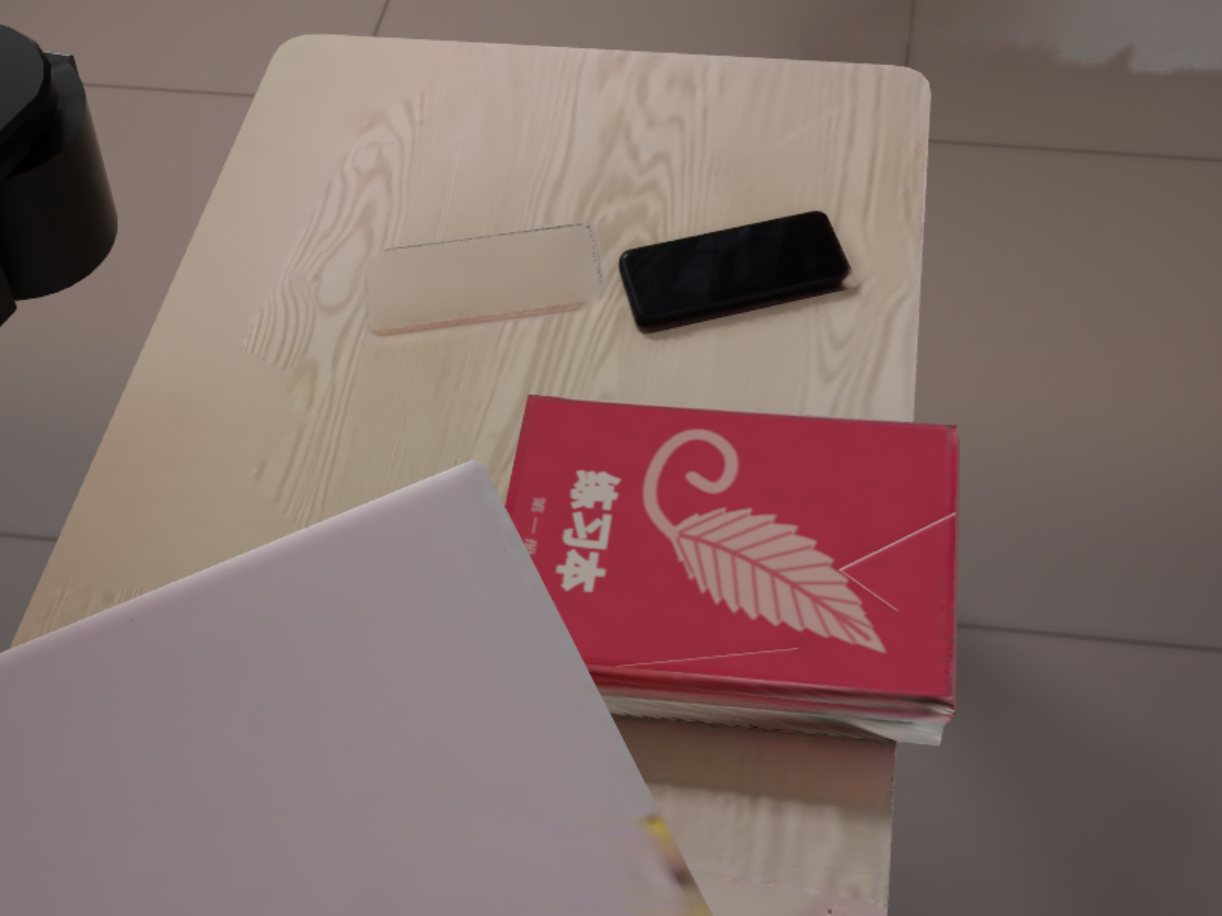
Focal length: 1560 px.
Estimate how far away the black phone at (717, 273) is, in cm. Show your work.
Physical size ≈ 17.2 cm
Opposite edges: (625, 294), (842, 246)
Size in the image = √((842 - 625)² + (294 - 246)²) = 222 px
Depth = focal length × physical size / size in the image = 1560 × 17.2 / 222 = 120.9 cm
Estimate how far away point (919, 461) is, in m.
1.028
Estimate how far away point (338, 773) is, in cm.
60.7
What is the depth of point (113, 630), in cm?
64.7
